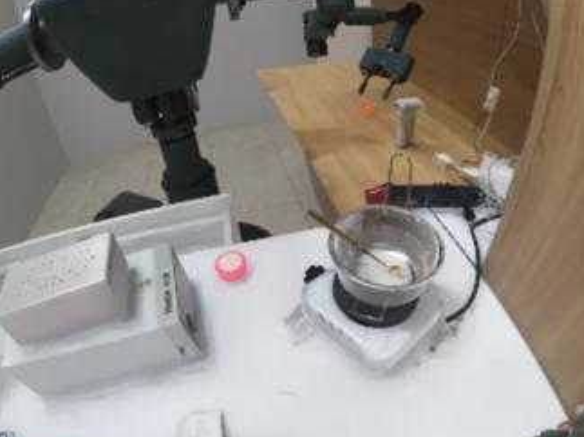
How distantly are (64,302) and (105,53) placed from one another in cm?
47.0

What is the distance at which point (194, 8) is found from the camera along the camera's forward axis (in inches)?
19.76

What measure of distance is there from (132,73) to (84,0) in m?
0.20

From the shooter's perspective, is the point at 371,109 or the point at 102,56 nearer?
the point at 102,56

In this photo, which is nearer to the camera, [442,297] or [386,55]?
[442,297]

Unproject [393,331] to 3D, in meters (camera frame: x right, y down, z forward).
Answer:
(0.109, 0.119, 0.335)

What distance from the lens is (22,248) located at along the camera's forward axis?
637 mm

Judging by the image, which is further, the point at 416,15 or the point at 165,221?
the point at 416,15

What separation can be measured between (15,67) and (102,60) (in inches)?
8.22

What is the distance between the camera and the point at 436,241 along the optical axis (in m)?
0.34

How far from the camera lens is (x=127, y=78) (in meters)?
0.59

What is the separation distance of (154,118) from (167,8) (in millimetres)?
333

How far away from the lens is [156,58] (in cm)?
57.1

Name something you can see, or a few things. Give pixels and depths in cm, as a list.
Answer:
- grey hammer-shaped appliance (405,112): 69.0 cm
- light grey box (47,300): 28.4 cm
- silver pot (395,232): 38.9 cm

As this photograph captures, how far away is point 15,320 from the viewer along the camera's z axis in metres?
0.28

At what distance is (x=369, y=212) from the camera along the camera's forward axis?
38.2cm

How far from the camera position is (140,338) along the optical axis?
32.4 centimetres

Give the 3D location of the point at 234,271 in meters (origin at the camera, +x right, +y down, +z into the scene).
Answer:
(-0.080, 0.074, 0.460)
